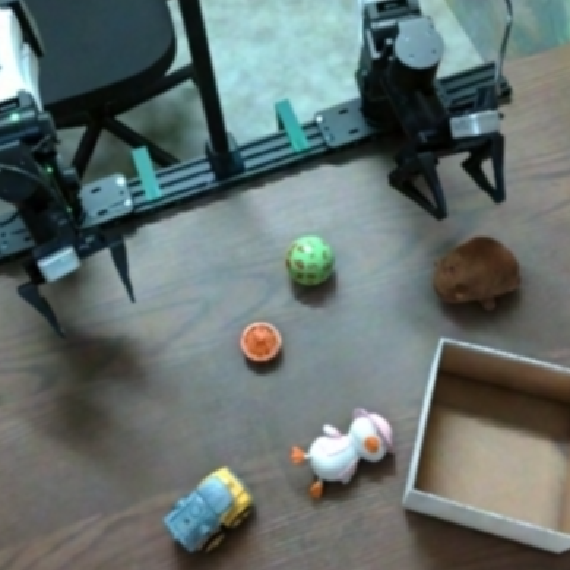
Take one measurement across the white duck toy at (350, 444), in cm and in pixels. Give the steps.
Physical size ≈ 10.5 cm
Endpoints: (313, 469), (386, 422)
Size in pixels = sqrt((386 - 313)^2 + (469 - 422)^2) = 87 px
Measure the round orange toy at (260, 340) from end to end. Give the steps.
Physical size ≈ 5.4 cm
Endpoints: (260, 323), (260, 362)
Size in pixels = 362 - 323 = 39 px
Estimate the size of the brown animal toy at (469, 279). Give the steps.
Physical size ≈ 10.9 cm
Endpoints: (440, 298), (512, 253)
Size in pixels = sqrt((512 - 440)^2 + (298 - 253)^2) = 85 px
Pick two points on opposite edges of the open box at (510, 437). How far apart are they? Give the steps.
Physical size ≈ 20.0 cm
Endpoints: (489, 531), (529, 359)
Size in pixels = sqrt((529 - 489)^2 + (531 - 359)^2) = 177 px
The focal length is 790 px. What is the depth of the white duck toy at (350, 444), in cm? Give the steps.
Distance = focal length * physical size / size in pixels = 790 * 10.5 / 87 = 95.3 cm
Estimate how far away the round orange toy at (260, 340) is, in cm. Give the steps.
Distance = focal length * physical size / size in pixels = 790 * 5.4 / 39 = 109.4 cm
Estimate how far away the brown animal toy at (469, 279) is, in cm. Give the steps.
Distance = focal length * physical size / size in pixels = 790 * 10.9 / 85 = 101.3 cm
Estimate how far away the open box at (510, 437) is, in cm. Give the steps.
Distance = focal length * physical size / size in pixels = 790 * 20.0 / 177 = 89.3 cm
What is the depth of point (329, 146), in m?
1.17
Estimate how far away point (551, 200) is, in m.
1.13
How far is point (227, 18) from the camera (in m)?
2.33
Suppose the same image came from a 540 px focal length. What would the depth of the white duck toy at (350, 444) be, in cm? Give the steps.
Distance = focal length * physical size / size in pixels = 540 * 10.5 / 87 = 65.2 cm
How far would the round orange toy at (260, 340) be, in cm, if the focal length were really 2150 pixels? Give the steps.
Distance = focal length * physical size / size in pixels = 2150 * 5.4 / 39 = 297.7 cm
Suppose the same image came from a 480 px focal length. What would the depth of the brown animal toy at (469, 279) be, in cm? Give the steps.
Distance = focal length * physical size / size in pixels = 480 * 10.9 / 85 = 61.6 cm
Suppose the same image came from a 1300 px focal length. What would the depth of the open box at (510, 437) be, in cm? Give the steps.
Distance = focal length * physical size / size in pixels = 1300 * 20.0 / 177 = 146.9 cm
